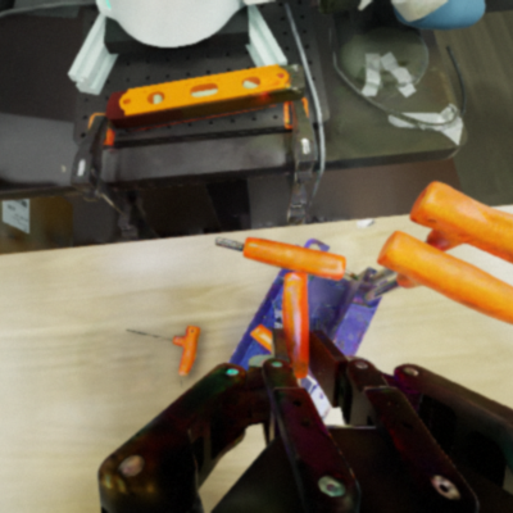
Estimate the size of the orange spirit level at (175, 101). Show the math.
True size ≈ 22.7 cm
Endpoints: (105, 113), (304, 80)
Size in pixels = √((304 − 105)² + (113 − 80)²) = 202 px
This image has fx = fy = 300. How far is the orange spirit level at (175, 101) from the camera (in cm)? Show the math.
Distance = focal length × true size ÷ size in pixels = 300 × 22.7 ÷ 202 = 33.7 cm
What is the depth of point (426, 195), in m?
0.167
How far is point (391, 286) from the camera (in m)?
0.240
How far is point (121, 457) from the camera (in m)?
0.075
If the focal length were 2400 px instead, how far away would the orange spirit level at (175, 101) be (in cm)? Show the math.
Distance = focal length × true size ÷ size in pixels = 2400 × 22.7 ÷ 202 = 269.7 cm
